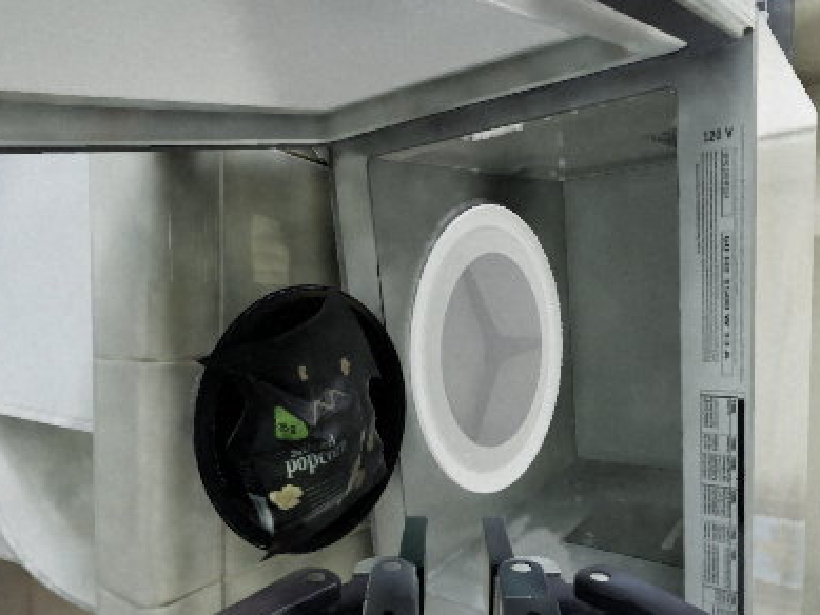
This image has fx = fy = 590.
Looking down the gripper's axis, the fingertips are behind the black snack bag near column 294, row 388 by 0.166 m.
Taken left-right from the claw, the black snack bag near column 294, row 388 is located 0.093 m to the left.
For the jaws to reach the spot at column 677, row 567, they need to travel 0.193 m to the right, 0.144 m down and 0.289 m forward.
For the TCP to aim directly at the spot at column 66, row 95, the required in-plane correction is 0.161 m to the left and 0.164 m up.
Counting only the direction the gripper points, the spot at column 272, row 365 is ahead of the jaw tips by 0.158 m.
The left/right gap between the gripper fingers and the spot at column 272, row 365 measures 0.103 m to the left.
